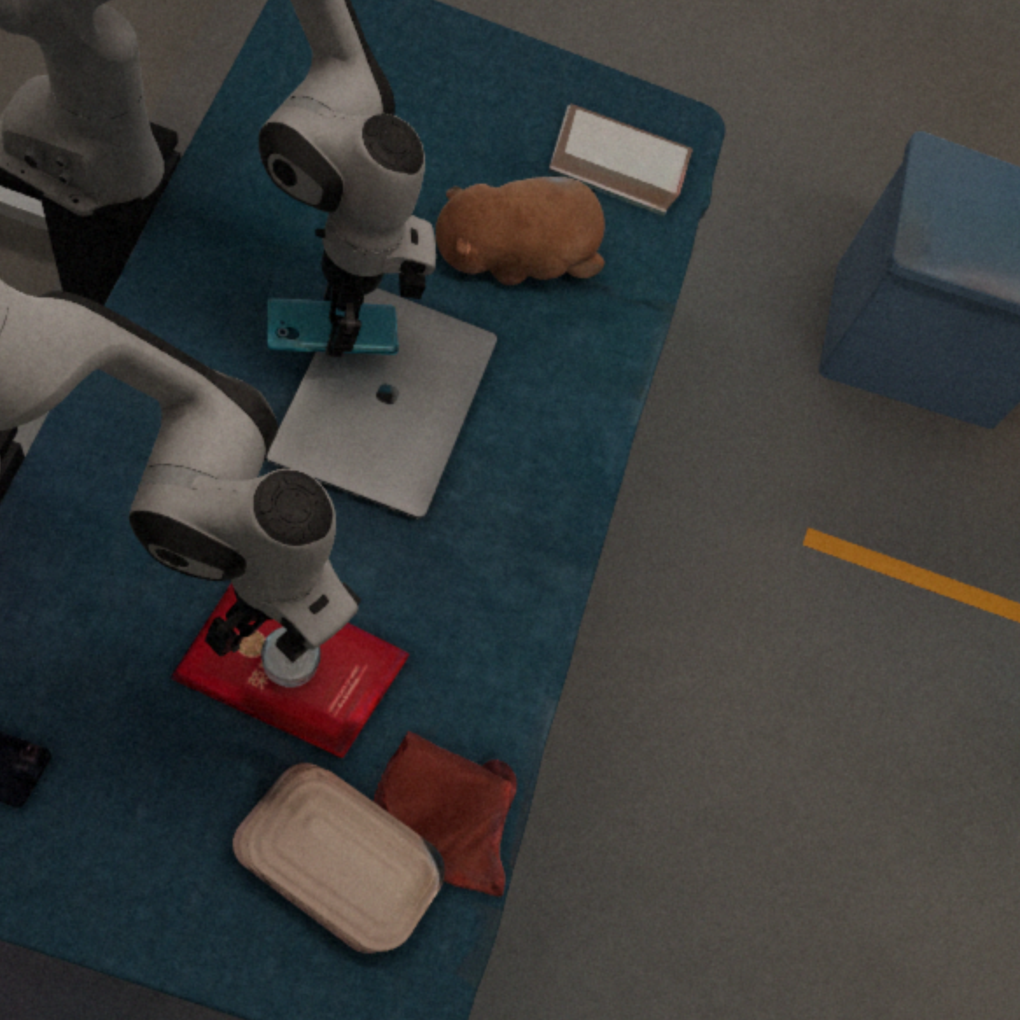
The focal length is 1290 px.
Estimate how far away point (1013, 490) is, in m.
2.75
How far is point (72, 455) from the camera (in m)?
1.58
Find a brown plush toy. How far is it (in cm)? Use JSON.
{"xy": [483, 224], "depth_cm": 171.9}
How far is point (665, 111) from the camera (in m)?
1.98
